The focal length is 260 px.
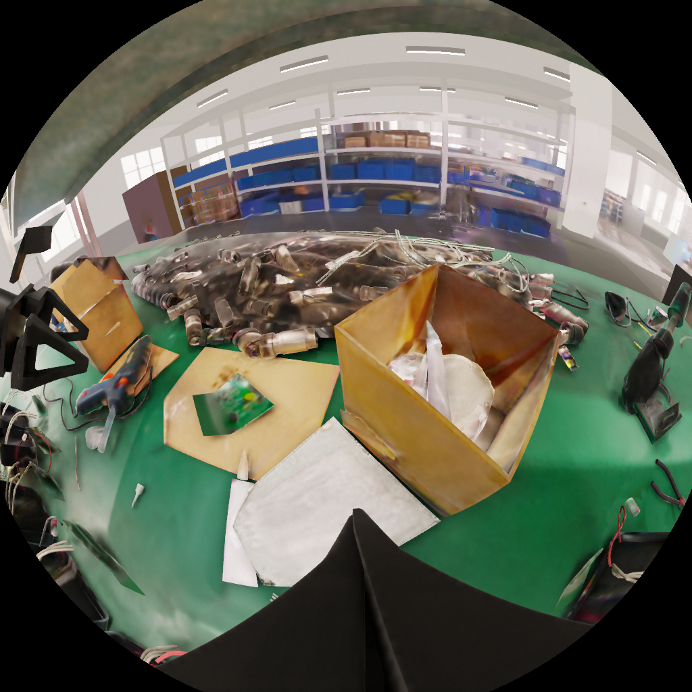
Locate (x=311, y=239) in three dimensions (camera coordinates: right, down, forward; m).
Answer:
(-0.085, -0.259, 0.588)

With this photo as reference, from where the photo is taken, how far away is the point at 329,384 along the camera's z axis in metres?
0.328

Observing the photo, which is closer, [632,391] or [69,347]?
[69,347]

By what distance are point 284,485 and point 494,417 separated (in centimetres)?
24.5

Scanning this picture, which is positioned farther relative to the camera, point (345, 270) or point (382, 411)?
point (345, 270)

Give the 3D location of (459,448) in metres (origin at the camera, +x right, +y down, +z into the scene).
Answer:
(0.058, 0.053, 0.117)

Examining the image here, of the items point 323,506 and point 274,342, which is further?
point 274,342

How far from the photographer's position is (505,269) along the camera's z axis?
0.465m

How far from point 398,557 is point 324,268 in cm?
46.9

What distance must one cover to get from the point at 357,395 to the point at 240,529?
0.165m

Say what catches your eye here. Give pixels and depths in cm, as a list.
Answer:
- white glue tube (435, 372): 21.9 cm

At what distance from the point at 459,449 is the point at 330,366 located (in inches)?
9.77

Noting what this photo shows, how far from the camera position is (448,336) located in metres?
0.283

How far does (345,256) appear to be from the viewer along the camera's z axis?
17.69 inches

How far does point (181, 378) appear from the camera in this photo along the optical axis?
35.3 centimetres

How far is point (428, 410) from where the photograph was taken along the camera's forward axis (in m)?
0.125

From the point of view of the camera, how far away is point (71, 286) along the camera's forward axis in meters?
0.271

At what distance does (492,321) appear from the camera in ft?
0.729
